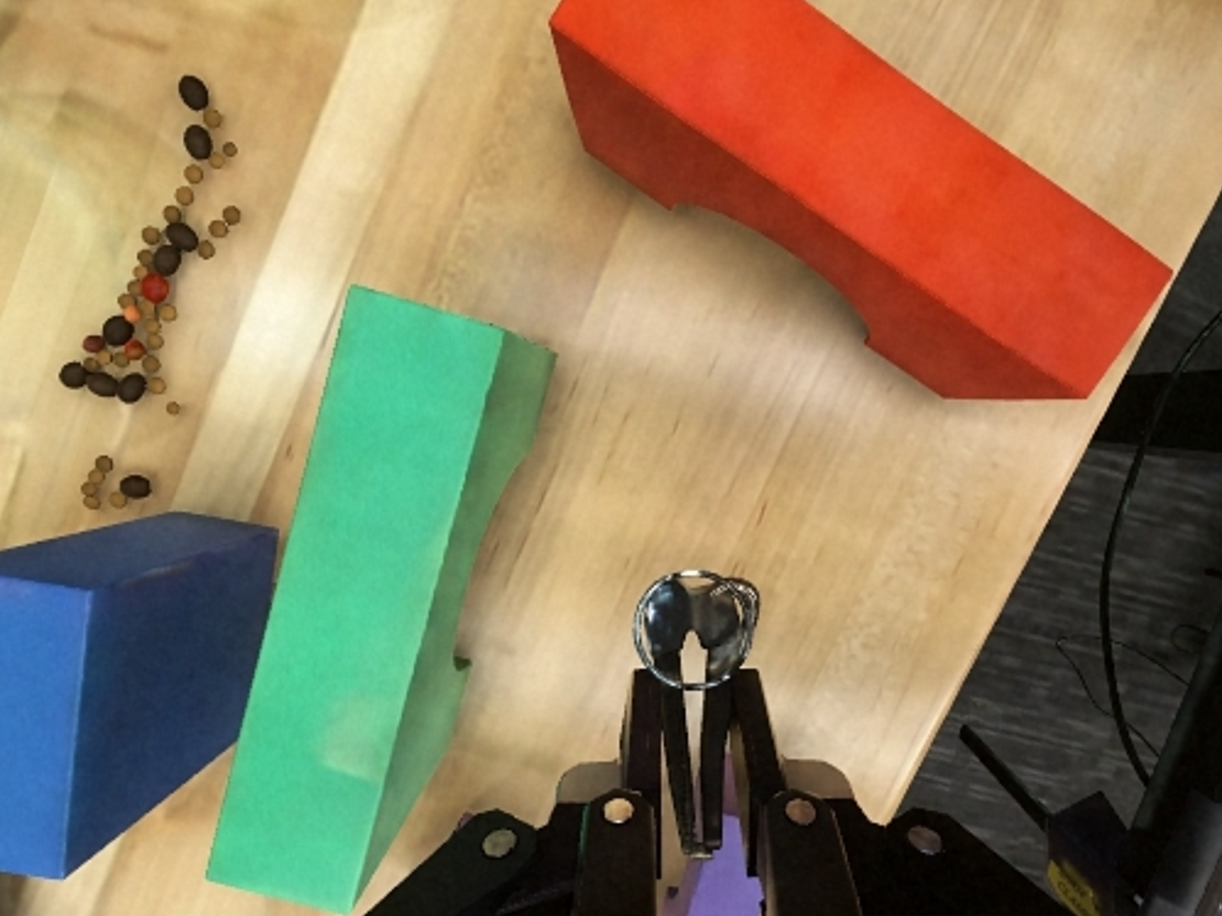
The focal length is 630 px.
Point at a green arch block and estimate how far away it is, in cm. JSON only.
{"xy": [356, 718], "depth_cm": 15.2}
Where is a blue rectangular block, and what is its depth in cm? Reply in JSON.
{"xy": [106, 630], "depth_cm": 15.5}
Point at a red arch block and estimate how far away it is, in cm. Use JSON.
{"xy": [828, 116], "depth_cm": 14.1}
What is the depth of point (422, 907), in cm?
8.8
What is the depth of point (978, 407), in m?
0.22
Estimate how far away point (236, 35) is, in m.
0.21
